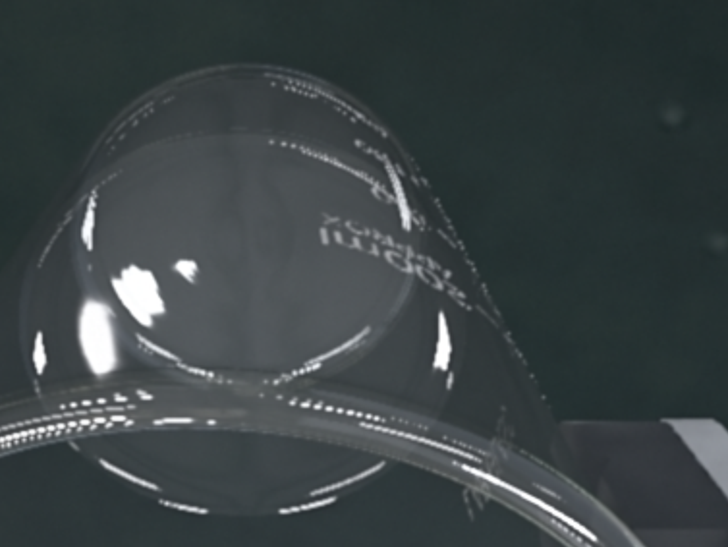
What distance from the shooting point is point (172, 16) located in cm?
15.9

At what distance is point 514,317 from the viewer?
0.201 m

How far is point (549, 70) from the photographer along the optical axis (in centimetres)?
17.5

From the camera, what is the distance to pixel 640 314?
20.5 cm

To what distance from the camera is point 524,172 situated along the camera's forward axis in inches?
7.27
